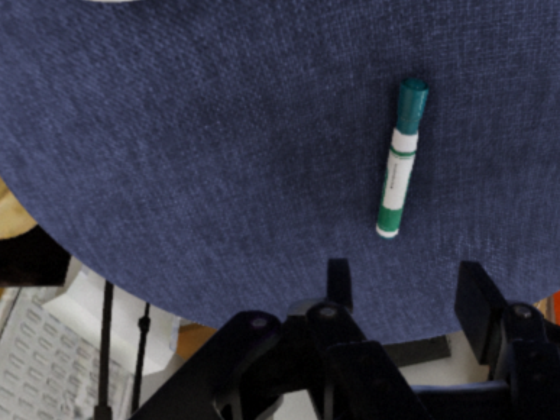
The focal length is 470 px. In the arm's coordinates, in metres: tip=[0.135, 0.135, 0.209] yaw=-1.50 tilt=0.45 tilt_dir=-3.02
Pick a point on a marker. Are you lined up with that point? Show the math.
Marker: at (385, 220)
Going straight down, the gripper lands at: (368, 79)
Gap right in the image ≈ 0.020 m
Gap up in the image ≈ -0.108 m
Image right, in the arm's axes = (cos(yaw), sin(yaw)) = (cos(-1.50), sin(-1.50)) = (0.071, -0.997)
Image up, in the arm's axes = (-sin(yaw), cos(yaw)) = (0.997, 0.071)
Move = gap right · image right + gap up · image up = 0.020 · (0.071, -0.997) + (-0.108) · (0.997, 0.071) = (-0.106, -0.028) m
Target = tip + move = (0.135, 0.135) + (-0.106, -0.028) = (0.029, 0.107) m
Distance to move = √((-0.106)² + (-0.028)²) = 0.110 m
Lined up (within 0.02 m)? 0.110 ≥ 0.02, so no
